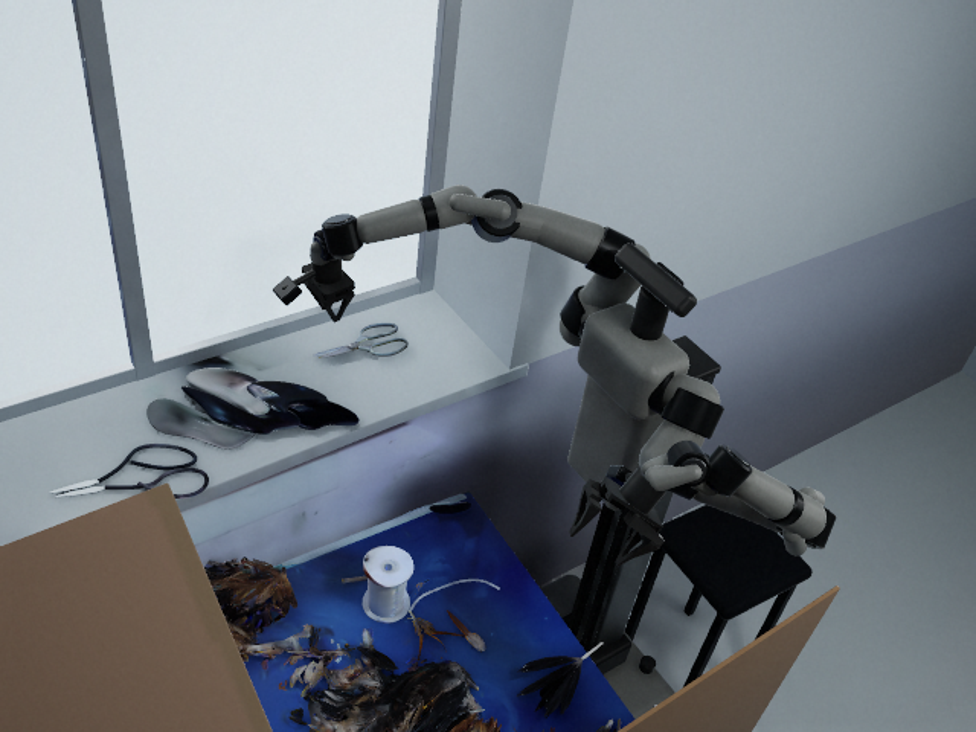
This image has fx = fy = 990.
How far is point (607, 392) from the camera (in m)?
1.839
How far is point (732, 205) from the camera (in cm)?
231.5
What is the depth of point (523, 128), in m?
1.888
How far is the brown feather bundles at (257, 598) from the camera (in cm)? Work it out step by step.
True span ~ 13.7 cm
Edges: (241, 560), (268, 625)
Span in pixels = sqrt((268 - 241)**2 + (625 - 560)**2) = 70 px
Depth = focal length * true span / span in pixels = 990 * 13.7 / 70 = 193.8 cm
